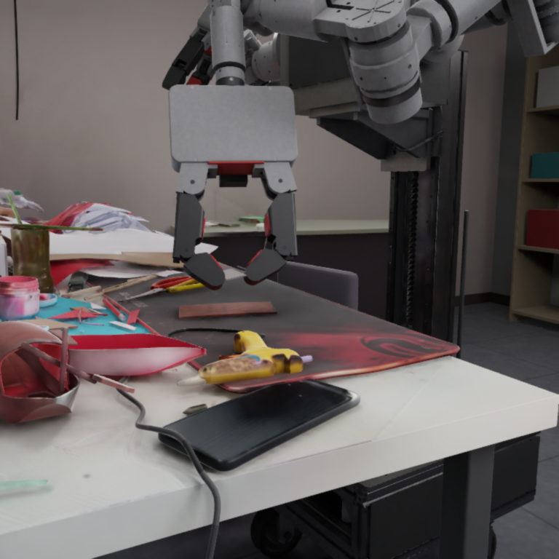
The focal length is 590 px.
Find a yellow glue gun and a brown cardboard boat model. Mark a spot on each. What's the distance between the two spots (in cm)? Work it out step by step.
Yellow glue gun: pixel (285, 362), depth ≈ 58.9 cm
Brown cardboard boat model: pixel (36, 383), depth ≈ 56.9 cm
Offset in the image plane ≈ 24.2 cm
Depth offset = 58.9 - 56.9 = 2.0 cm
Distance = √(offset in the image plane² + depth offset²) = √(24.2² + 2.0²) = 24.3 cm
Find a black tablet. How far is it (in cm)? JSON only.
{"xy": [237, 440], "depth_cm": 43.6}
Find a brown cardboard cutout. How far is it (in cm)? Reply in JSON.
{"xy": [159, 258], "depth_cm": 125.0}
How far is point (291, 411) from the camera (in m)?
0.491
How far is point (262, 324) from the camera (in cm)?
79.1
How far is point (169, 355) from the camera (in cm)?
58.5
